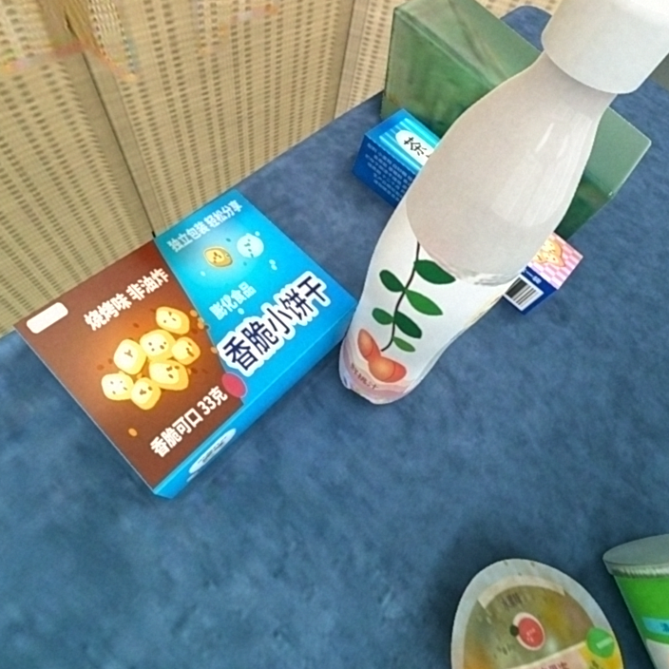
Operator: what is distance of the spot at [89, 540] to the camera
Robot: 0.243 m
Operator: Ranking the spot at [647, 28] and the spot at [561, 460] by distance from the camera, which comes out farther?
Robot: the spot at [561, 460]
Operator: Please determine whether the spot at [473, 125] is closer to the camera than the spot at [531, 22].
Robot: yes
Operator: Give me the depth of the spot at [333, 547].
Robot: 0.265 m
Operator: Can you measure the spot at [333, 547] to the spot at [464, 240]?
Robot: 0.209 m
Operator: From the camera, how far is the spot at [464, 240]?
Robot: 0.148 m
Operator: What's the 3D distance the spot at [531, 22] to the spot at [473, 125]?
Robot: 0.668 m
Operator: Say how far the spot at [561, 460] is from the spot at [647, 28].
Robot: 0.298 m
